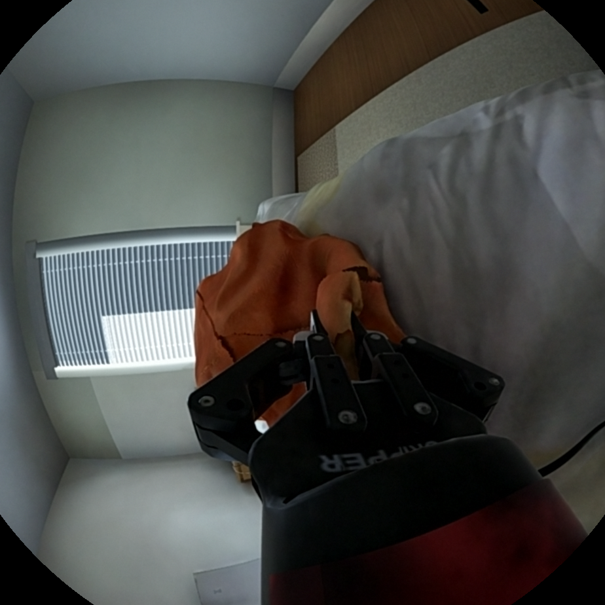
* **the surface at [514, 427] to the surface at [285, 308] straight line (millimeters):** 222
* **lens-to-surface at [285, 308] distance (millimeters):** 258
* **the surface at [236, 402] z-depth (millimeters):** 82
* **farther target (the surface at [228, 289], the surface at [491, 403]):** surface at [228, 289]
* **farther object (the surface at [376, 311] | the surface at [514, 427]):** surface at [376, 311]
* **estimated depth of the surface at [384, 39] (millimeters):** 797
